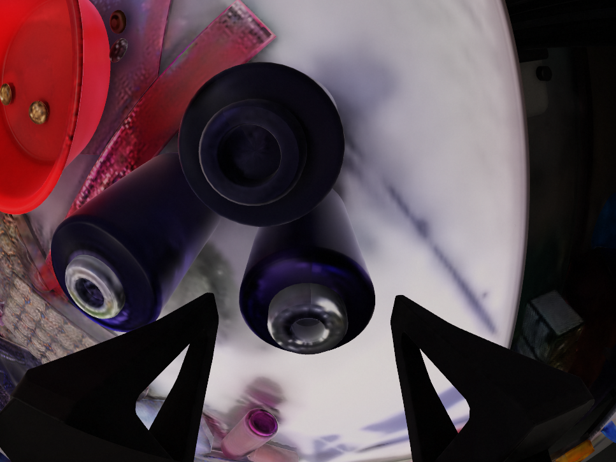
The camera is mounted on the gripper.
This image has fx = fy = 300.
Q: Which gripper-frame move puts the fingers right at the pink cylinder seen at [244, 443]? Measure in m. Use a full sentence.
A: For the tool tip to get to the pink cylinder seen at [244, 443], move it 0.063 m to the left, 0.228 m down and 0.042 m forward.
Q: Is the spot at pixel [18, 315] within a radius of 0.16 m around the gripper fingertips? Answer yes or no.
A: no
Q: How far ahead of the fingertips is the spot at pixel [223, 23], measured along the gripper's pointing direction? Measure in m. Use a full sentence.
A: Moving straight along its axis, the tool tip reaches the level of the spot at pixel [223, 23] after 0.072 m.
Q: What's the horizontal offset of the spot at pixel [223, 23] from the tool tip in this view? Measure in m. Use a full sentence.
A: Compared with the fingertips, the spot at pixel [223, 23] sits off to the side by 0.042 m to the left.
